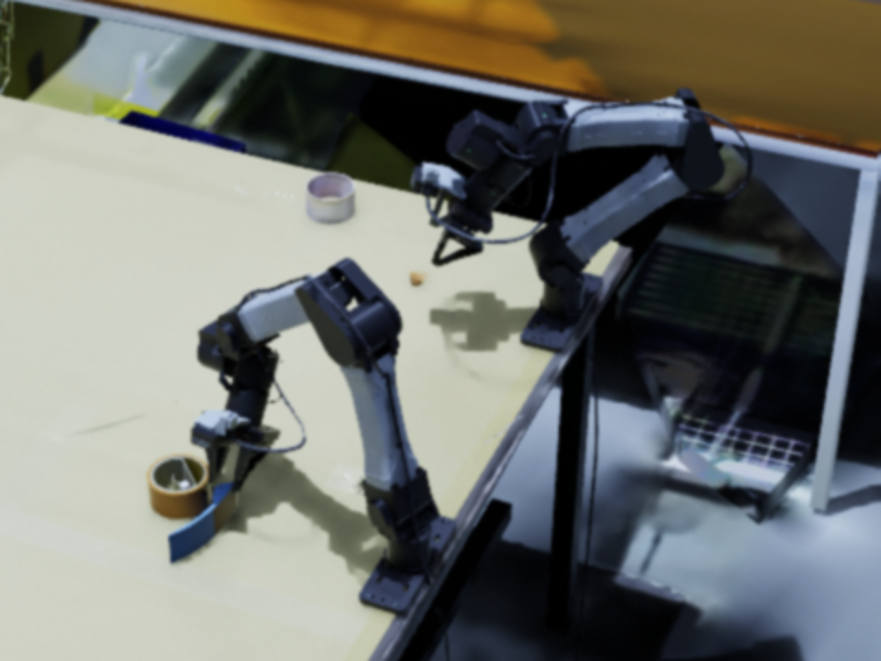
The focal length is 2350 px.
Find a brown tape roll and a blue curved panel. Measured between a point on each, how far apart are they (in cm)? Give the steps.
Brown tape roll: pixel (191, 502), depth ≈ 338.4 cm
Blue curved panel: pixel (222, 504), depth ≈ 335.5 cm
Offset in the image plane ≈ 4.4 cm
Depth offset = 338.4 - 335.5 = 2.9 cm
Distance = √(offset in the image plane² + depth offset²) = √(4.4² + 2.9²) = 5.3 cm
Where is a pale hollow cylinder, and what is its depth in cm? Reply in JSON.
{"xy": [315, 191], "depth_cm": 396.5}
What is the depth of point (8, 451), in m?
3.538
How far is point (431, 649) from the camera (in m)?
4.028
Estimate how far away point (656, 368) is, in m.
4.821
